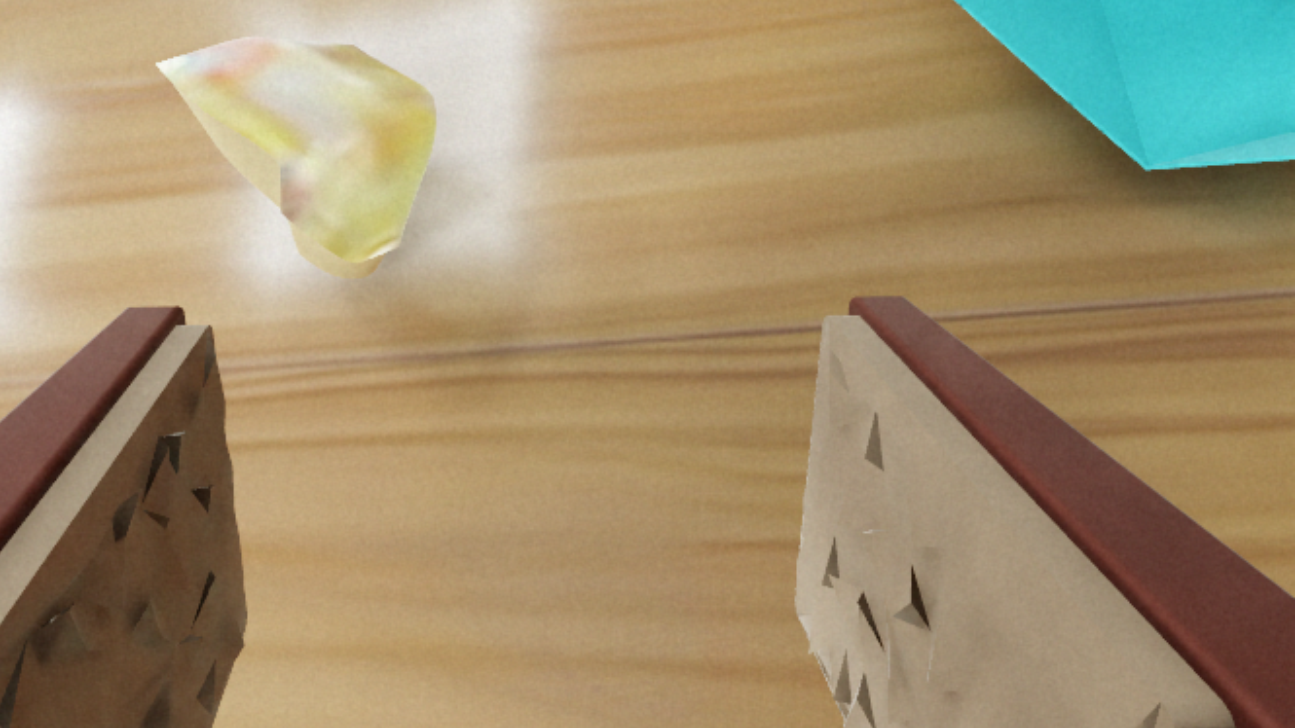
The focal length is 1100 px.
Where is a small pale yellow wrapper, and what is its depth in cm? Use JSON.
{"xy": [295, 104], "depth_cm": 26.4}
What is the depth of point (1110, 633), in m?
0.04
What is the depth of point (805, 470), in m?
0.23
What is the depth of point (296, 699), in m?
0.25
